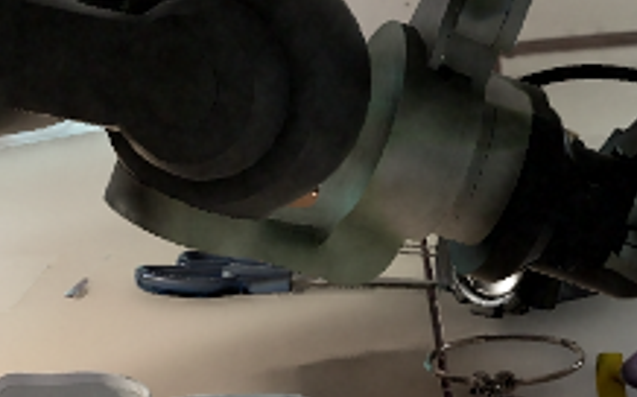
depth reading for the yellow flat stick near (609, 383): 131.1 centimeters.
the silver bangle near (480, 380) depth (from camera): 131.6 centimeters.
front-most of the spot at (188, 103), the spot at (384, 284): The spot at (188, 103).
